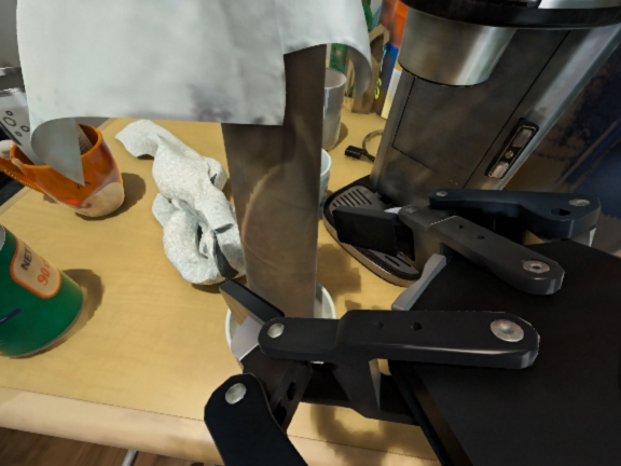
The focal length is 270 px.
the spot at [406, 460] camera distance:
22 cm
camera-to-clear plastic jar located at [0, 288] distance:
20 cm
direct distance the clear plastic jar located at [0, 288]–the white towel located at [194, 249]:
14 cm
farther object (the spot at [574, 73] | the white towel located at [194, 249]):
the white towel located at [194, 249]
